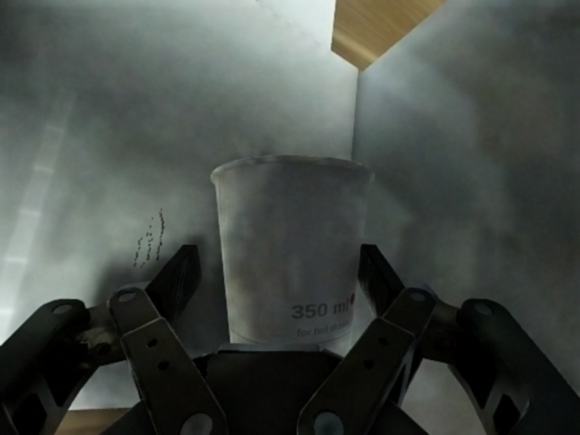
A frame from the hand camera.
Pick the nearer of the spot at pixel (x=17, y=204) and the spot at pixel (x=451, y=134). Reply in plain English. It's the spot at pixel (x=17, y=204).
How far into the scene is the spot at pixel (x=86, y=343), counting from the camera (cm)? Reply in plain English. Maybe 9.4 cm.
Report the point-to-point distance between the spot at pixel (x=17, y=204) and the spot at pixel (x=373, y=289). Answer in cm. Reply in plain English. They're about 16.9 cm apart.
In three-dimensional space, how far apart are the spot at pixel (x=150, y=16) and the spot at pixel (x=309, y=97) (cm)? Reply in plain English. approx 12.7 cm
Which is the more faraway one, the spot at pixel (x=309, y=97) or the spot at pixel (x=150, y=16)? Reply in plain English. Probably the spot at pixel (x=309, y=97).
